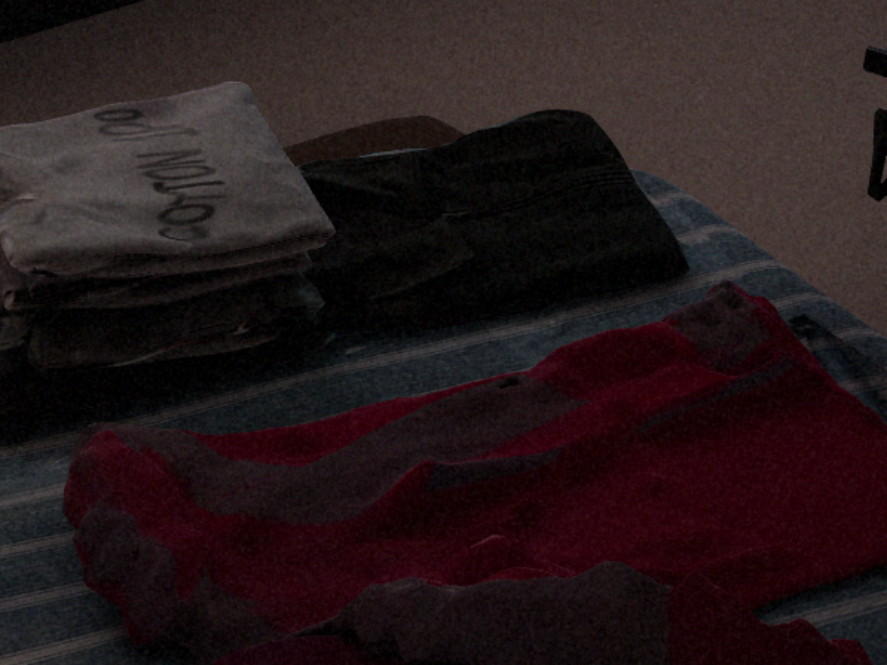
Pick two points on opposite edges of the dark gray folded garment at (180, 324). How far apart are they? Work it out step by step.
True span ≈ 26.5 cm
Opposite edges: (23, 354), (322, 298)
Span in the image = sqrt((322 - 23)^2 + (354 - 298)^2) = 304 px
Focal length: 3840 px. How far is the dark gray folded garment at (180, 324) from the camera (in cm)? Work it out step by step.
Depth = focal length * true span / span in the image = 3840 * 26.5 / 304 = 334.7 cm
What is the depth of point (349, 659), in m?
2.808
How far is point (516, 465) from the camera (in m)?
3.122
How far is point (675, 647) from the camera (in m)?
2.718
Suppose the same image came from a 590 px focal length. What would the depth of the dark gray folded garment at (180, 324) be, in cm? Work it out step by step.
Depth = focal length * true span / span in the image = 590 * 26.5 / 304 = 51.4 cm
